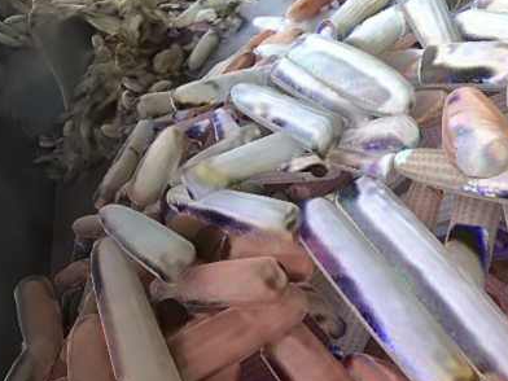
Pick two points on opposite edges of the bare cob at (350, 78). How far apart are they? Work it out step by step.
Real size ≈ 4.8 cm
Endpoints: (340, 94), (367, 53)
Size in the image = √((367 - 340)² + (94 - 53)²) = 49 px
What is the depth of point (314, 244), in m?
0.33
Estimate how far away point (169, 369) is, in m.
0.30
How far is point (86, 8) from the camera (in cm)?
100.7
